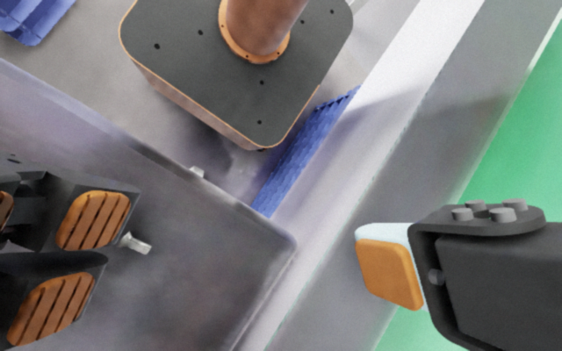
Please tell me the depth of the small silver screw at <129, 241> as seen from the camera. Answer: 91mm.
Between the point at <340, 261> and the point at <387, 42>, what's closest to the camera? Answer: The point at <340, 261>.
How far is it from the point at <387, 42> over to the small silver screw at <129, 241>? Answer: 1308mm.
